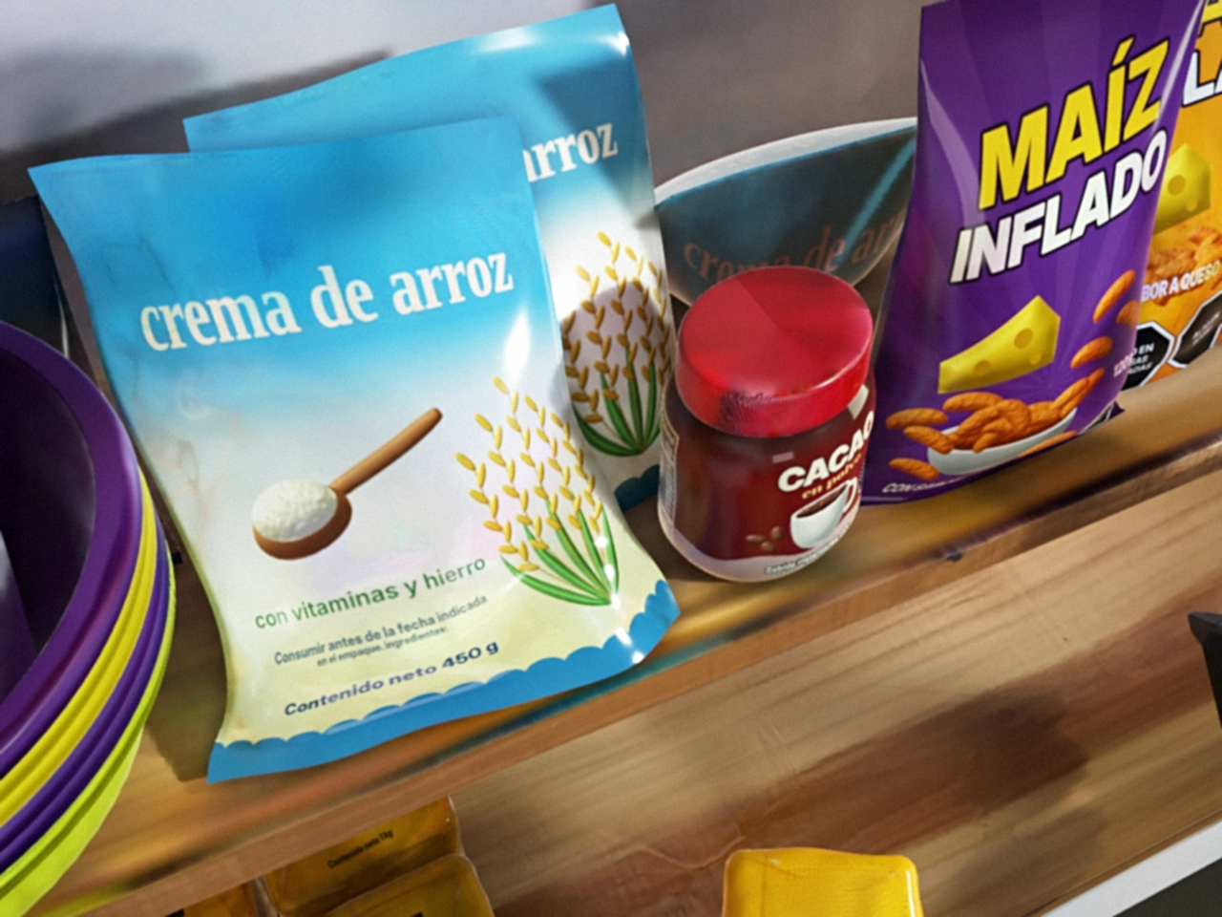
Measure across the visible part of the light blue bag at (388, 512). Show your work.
True size ≈ 21.9 cm
Edges: (282, 147), (449, 720)
Size in pixels = sqrt((449 - 282)^2 + (720 - 147)^2) = 597 px
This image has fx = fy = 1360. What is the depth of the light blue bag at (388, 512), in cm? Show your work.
Depth = focal length * true size / size in pixels = 1360 * 21.9 / 597 = 49.9 cm
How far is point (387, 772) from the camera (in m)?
0.49
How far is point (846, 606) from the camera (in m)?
0.55
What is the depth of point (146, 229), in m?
0.48
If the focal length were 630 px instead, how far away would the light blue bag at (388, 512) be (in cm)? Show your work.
Depth = focal length * true size / size in pixels = 630 * 21.9 / 597 = 23.1 cm
